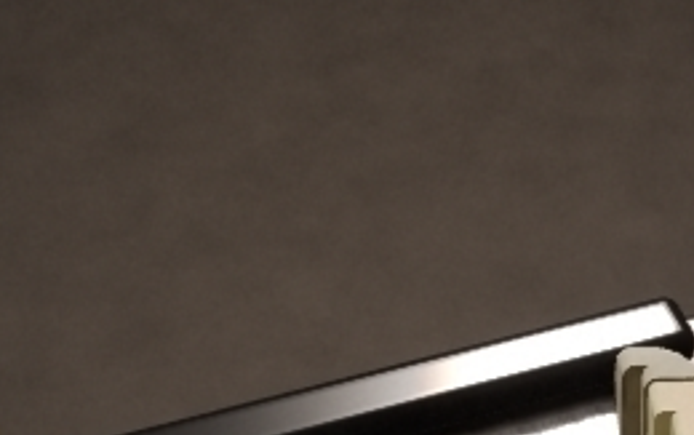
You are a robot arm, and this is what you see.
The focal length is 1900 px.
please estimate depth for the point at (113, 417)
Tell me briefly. 1.27 m from the camera.
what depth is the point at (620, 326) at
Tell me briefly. Close to 0.29 m.
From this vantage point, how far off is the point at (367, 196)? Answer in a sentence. The point at (367, 196) sits about 1.42 m away.
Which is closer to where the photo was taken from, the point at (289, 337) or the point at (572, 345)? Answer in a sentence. The point at (572, 345) is the nearer one.
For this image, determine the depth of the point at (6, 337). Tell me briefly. Roughly 1.33 m.
